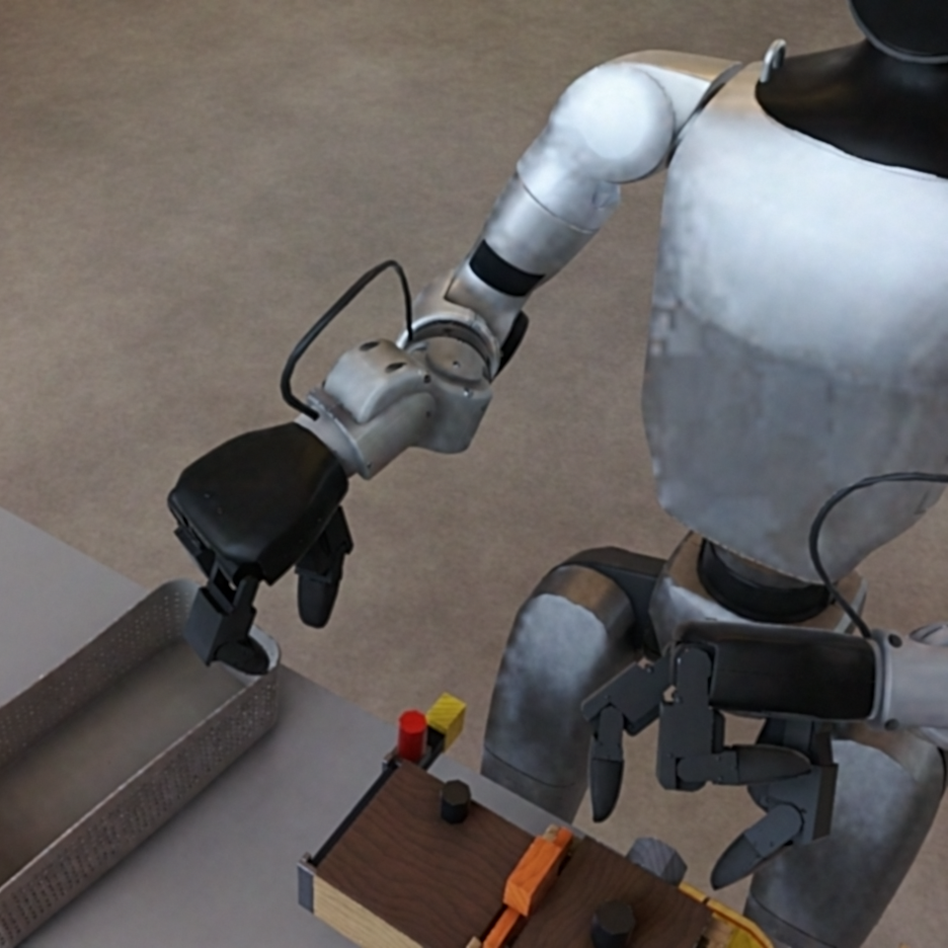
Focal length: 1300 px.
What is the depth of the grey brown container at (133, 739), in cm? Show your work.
Real span: about 11.4 cm
Opposite edges: (30, 684), (151, 833)
Span in the image = sqrt((151 - 30)^2 + (833 - 684)^2) = 192 px
Depth = focal length * real span / span in the image = 1300 * 11.4 / 192 = 77.2 cm
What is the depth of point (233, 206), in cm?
265.1
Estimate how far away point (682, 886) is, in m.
0.70
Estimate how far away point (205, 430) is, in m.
2.15
